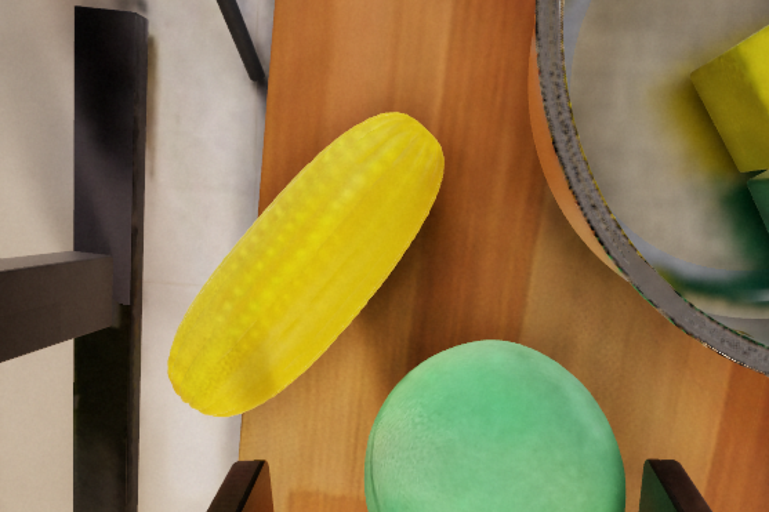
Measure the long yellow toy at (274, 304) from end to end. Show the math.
Real size: about 8.7 cm
Endpoints: (190, 406), (423, 126)
Apparent size = sqrt((423 - 190)^2 + (406 - 126)^2) = 364 px
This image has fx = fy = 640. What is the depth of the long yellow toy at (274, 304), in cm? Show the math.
Depth = focal length * real size / apparent size = 640 * 8.7 / 364 = 15.3 cm
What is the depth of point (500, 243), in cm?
17.4
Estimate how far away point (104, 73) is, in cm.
68.7
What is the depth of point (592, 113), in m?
0.166
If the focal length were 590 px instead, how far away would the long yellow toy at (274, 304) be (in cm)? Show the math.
Depth = focal length * real size / apparent size = 590 * 8.7 / 364 = 14.1 cm
